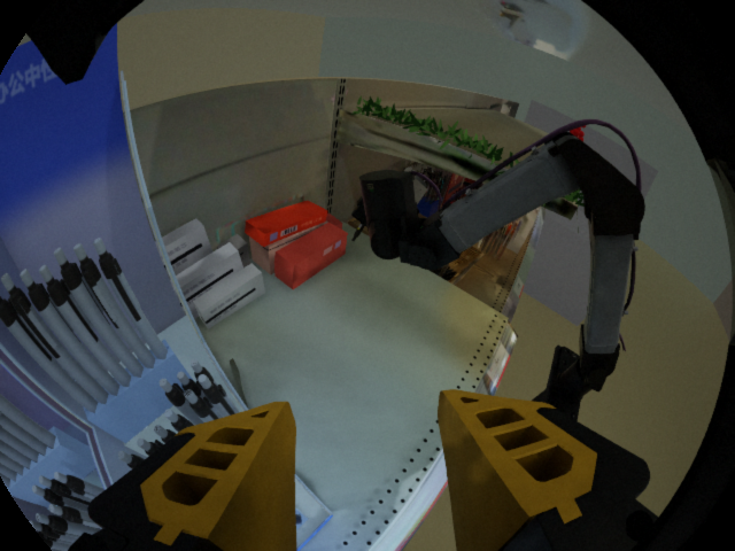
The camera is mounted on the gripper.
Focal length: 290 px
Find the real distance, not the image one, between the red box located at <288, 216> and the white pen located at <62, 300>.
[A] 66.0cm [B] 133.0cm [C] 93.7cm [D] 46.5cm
[D] 46.5cm
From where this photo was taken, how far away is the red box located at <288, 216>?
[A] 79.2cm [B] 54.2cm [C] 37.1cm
[B] 54.2cm
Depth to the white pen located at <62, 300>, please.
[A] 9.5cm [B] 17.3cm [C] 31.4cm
[A] 9.5cm
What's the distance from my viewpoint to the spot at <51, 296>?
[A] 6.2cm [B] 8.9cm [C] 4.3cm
[B] 8.9cm
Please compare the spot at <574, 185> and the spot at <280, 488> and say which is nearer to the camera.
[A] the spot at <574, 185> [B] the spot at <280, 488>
[B] the spot at <280, 488>
